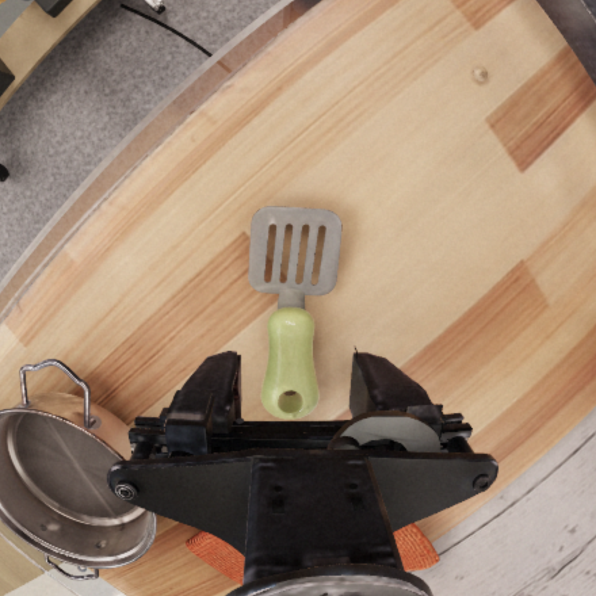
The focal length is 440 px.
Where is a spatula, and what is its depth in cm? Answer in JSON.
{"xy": [293, 331], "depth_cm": 16.5}
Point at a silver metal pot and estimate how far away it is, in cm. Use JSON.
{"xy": [25, 444], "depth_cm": 19.5}
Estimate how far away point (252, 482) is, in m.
0.088
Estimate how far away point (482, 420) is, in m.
0.192
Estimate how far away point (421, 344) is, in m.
0.183
